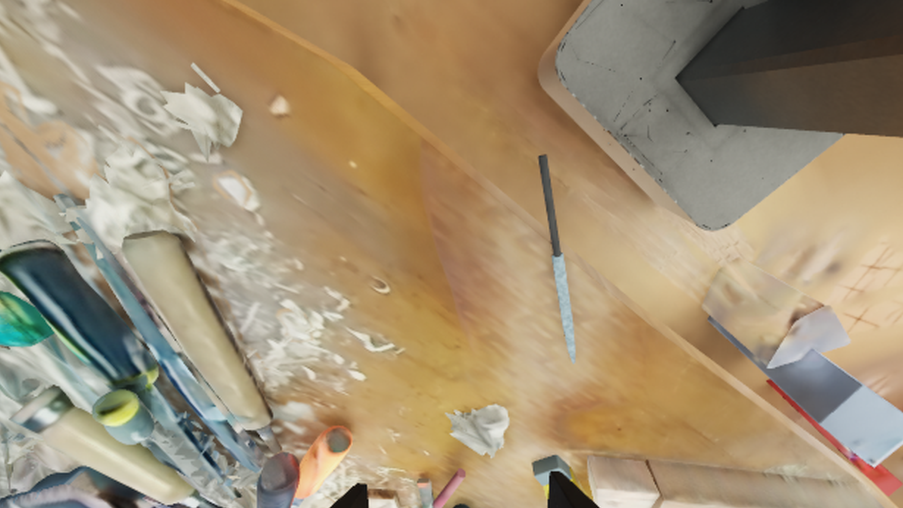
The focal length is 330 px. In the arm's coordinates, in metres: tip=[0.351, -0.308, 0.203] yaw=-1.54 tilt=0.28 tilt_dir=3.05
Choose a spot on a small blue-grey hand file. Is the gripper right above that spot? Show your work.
Small blue-grey hand file: pixel (563, 300)
Going straight down, the gripper lands at: (469, 283)
Error right in the image ≈ 0.058 m
Error up in the image ≈ -0.010 m
Image right, in the arm's axes = (cos(yaw), sin(yaw)) = (cos(-1.54), sin(-1.54)) = (0.031, -1.000)
Image up, in the arm's axes = (-sin(yaw), cos(yaw)) = (1.000, 0.031)
Move = error right * image right + error up * image up = 0.058 * (0.031, -1.000) + (-0.010) * (1.000, 0.031) = (-0.008, -0.058) m
Goal = tip + move = (0.351, -0.308) + (-0.008, -0.058) = (0.343, -0.366) m
Length of the move = sqrt((-0.008)^2 + (-0.058)^2) = 0.059 m
Lined up (within 0.02 m)? 0.059 >= 0.02, so no
